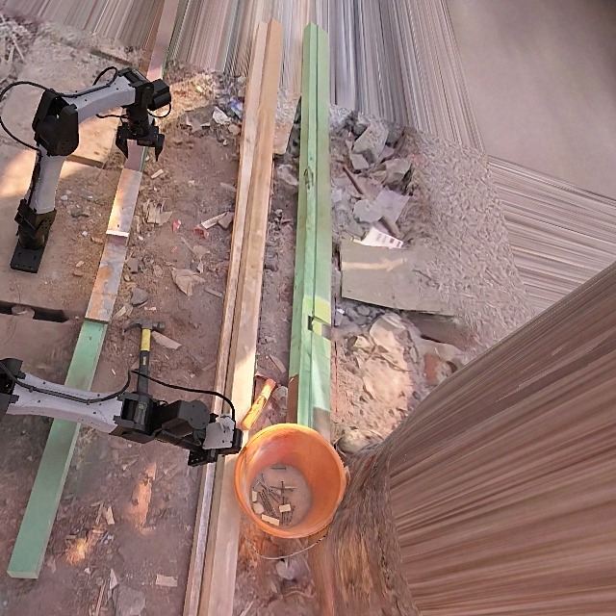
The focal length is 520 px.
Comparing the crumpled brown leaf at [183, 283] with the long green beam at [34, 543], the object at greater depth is the crumpled brown leaf.
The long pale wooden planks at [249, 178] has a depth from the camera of 6.0 feet.
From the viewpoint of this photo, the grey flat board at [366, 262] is 6.1 feet away.
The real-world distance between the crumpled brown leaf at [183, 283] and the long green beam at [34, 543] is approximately 2.6 feet.
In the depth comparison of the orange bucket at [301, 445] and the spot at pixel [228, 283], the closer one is the orange bucket at [301, 445].
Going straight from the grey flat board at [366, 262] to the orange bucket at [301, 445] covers 2.6 feet.
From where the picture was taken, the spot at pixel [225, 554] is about 3.7 feet away.
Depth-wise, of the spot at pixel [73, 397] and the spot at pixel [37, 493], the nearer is the spot at pixel [73, 397].
